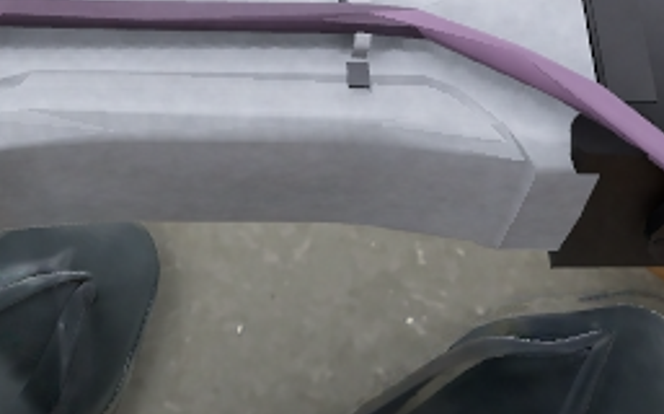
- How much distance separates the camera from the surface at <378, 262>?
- Approximately 92.5 cm.
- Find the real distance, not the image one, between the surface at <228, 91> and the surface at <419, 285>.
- Approximately 47.7 cm.
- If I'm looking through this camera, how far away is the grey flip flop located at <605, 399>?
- Approximately 87.5 cm.
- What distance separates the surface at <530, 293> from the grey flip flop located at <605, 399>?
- Approximately 7.5 cm.
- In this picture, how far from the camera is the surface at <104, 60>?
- Approximately 45.1 cm.
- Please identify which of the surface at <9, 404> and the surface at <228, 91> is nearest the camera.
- The surface at <228, 91>.
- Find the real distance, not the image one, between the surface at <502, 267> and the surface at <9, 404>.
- Approximately 24.6 cm.
